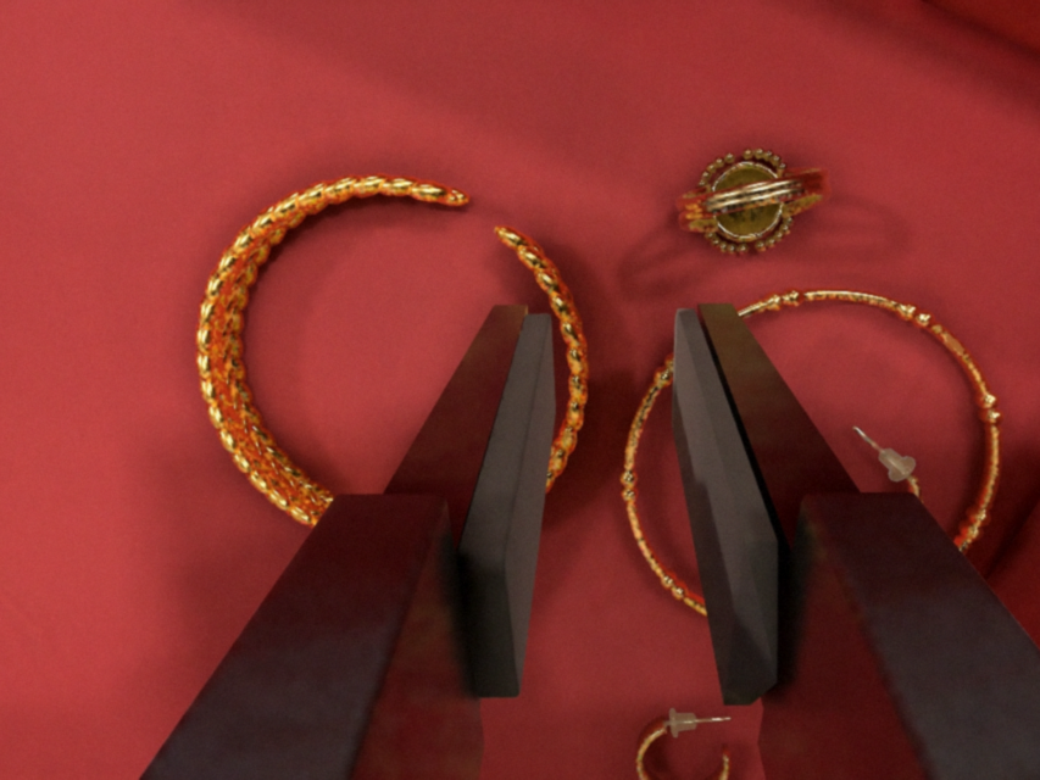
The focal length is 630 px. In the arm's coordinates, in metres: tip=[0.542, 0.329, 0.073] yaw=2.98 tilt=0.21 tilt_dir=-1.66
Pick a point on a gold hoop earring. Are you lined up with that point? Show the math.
Gold hoop earring: pixel (896, 462)
Going straight down, the gripper lands at: (612, 331)
Gap right in the image ≈ 0.045 m
Gap up in the image ≈ -0.021 m
Image right, in the arm's axes = (cos(yaw), sin(yaw)) = (cos(2.98), sin(2.98)) = (-0.987, 0.161)
Image up, in the arm's axes = (-sin(yaw), cos(yaw)) = (-0.161, -0.987)
Move = gap right × image right + gap up × image up = 0.045 × (-0.987, 0.161) + (-0.021) × (-0.161, -0.987) = (-0.041, 0.028) m
Goal = tip + move = (0.542, 0.329) + (-0.041, 0.028) = (0.501, 0.357) m
Length of the move = √((-0.041)² + 0.028²) = 0.050 m
Lined up (within 0.02 m)? 0.050 ≥ 0.02, so no
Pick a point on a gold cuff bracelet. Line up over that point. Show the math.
Gold cuff bracelet: pixel (229, 425)
Going straight down, the gripper lands at: (612, 331)
Gap right in the image ≈ -0.060 m
Gap up in the image ≈ -0.014 m
Image right, in the arm's axes = (cos(yaw), sin(yaw)) = (cos(2.98), sin(2.98)) = (-0.987, 0.161)
Image up, in the arm's axes = (-sin(yaw), cos(yaw)) = (-0.161, -0.987)
Move = gap right × image right + gap up × image up = -0.060 × (-0.987, 0.161) + (-0.014) × (-0.161, -0.987) = (0.061, 0.004) m
Goal = tip + move = (0.542, 0.329) + (0.061, 0.004) = (0.603, 0.333) m
Length of the move = √(0.061² + 0.004²) = 0.061 m
Lined up before the move (within 0.02 m)? 0.061 ≥ 0.02, so no
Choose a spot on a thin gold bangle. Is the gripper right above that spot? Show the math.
Thin gold bangle: pixel (986, 407)
Going straight down, the gripper lands at: (612, 331)
Gap right in the image ≈ 0.058 m
Gap up in the image ≈ -0.012 m
Image right, in the arm's axes = (cos(yaw), sin(yaw)) = (cos(2.98), sin(2.98)) = (-0.987, 0.161)
Image up, in the arm's axes = (-sin(yaw), cos(yaw)) = (-0.161, -0.987)
Move = gap right × image right + gap up × image up = 0.058 × (-0.987, 0.161) + (-0.012) × (-0.161, -0.987) = (-0.055, 0.021) m
Goal = tip + move = (0.542, 0.329) + (-0.055, 0.021) = (0.487, 0.350) m
Length of the move = √((-0.055)² + 0.021²) = 0.059 m
Lined up (within 0.02 m)? 0.059 ≥ 0.02, so no
